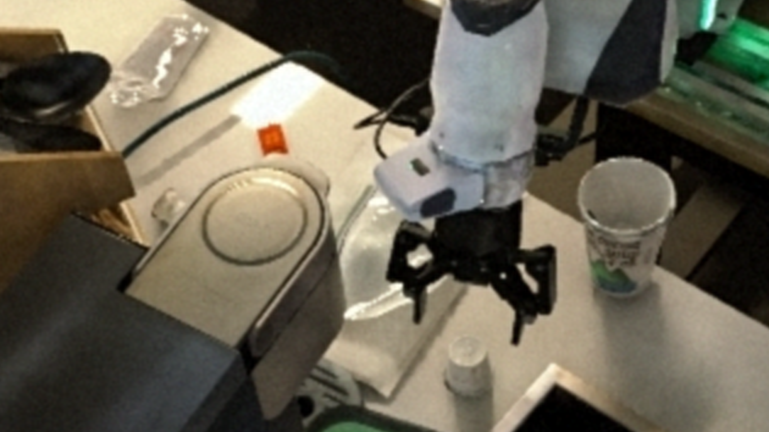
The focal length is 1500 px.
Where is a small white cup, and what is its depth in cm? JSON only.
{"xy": [460, 369], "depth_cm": 141.6}
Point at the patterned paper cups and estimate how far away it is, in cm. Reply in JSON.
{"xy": [621, 255], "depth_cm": 140.3}
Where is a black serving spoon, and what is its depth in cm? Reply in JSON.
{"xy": [54, 76], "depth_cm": 127.3}
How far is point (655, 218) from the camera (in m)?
1.438
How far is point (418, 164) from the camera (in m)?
1.216
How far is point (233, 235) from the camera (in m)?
1.169
